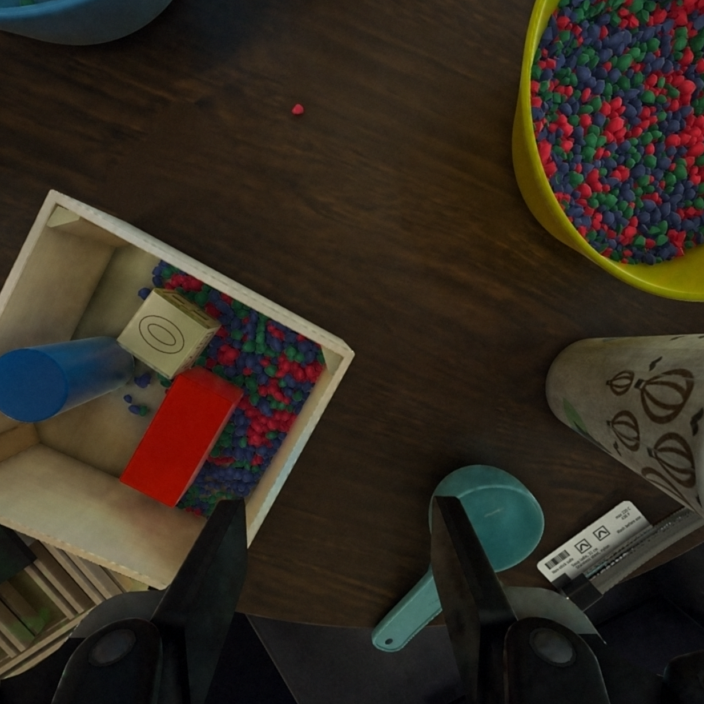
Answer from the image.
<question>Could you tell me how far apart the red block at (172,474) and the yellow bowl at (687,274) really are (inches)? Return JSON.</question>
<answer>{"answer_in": 10}</answer>
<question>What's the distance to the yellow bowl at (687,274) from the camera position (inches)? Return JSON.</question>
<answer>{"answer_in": 8}</answer>
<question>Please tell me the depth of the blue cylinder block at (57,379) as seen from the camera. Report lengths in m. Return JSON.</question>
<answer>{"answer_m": 0.15}</answer>
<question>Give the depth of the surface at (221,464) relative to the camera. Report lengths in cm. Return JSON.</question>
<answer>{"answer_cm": 22}</answer>
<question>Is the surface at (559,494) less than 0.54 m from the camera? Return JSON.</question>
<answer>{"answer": true}</answer>
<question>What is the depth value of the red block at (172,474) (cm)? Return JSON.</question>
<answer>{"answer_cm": 19}</answer>
